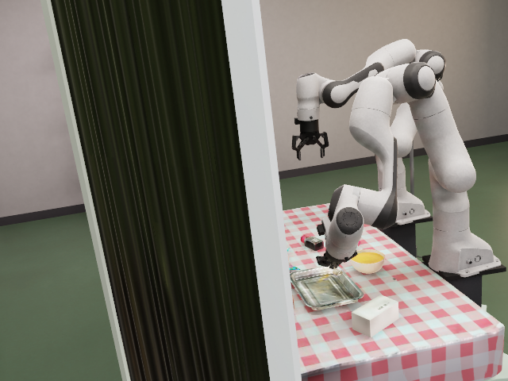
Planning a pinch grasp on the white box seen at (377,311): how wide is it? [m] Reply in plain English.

About 0.08 m, judging by the image.

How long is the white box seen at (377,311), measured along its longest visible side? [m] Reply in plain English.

About 0.15 m.

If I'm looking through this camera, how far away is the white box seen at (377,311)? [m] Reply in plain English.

That's 1.38 m.

